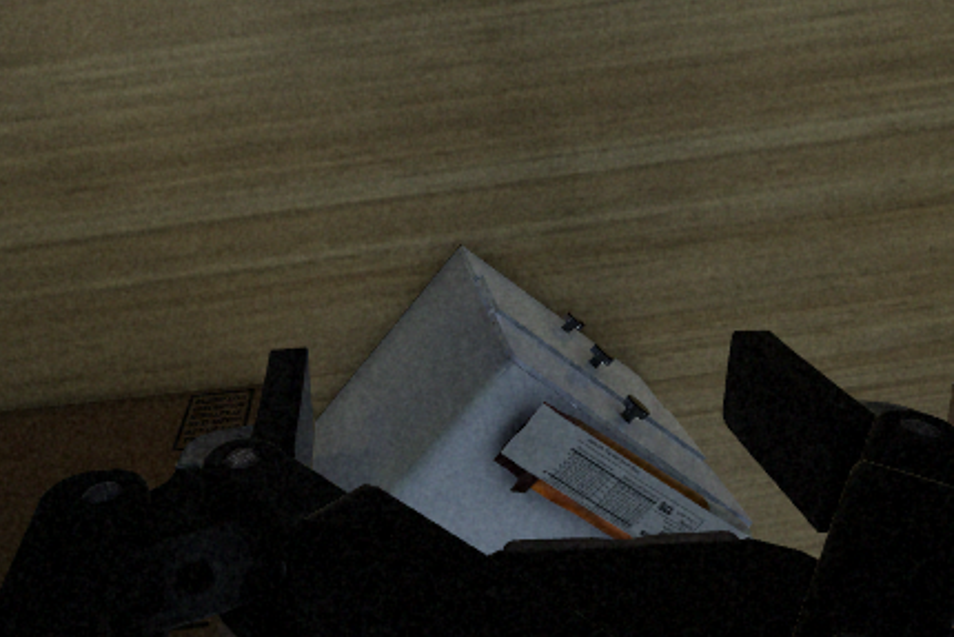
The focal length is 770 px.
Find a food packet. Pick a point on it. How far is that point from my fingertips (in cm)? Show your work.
Where the fingertips would meet: pixel (506, 354), depth: about 17.0 cm
Food packet: pixel (582, 464), depth: about 34.3 cm
Forward = object depth - fingertip depth = 34.3 - 17.0 = 17.3 cm
Right of the fingertips: about 6.1 cm
Down from the fingertips: about 6.9 cm
Distance = sqrt(forward^2 + right^2 + down^2) = sqrt(17.3^2 + 6.1^2 + 6.9^2) = 19.6 cm
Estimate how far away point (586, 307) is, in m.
0.516
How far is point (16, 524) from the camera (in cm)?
39.6
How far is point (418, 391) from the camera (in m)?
0.411
